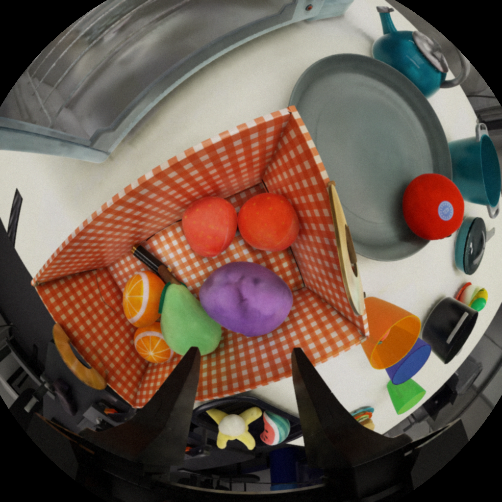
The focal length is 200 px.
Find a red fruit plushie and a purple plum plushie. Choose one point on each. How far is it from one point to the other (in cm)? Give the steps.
Red fruit plushie: at (210, 239), depth ≈ 15.8 cm
Purple plum plushie: at (249, 307), depth ≈ 14.6 cm
Difference across the image ≈ 6.0 cm
Depth difference = 15.8 - 14.6 = 1.2 cm
Straight-line distance = √(difference across the image² + depth difference²) = √(6.0² + 1.2²) = 6.1 cm
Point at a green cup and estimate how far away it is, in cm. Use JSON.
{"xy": [410, 393], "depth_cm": 23.2}
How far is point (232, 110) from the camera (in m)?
0.17
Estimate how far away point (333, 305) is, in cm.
17.2
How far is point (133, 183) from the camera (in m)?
0.10
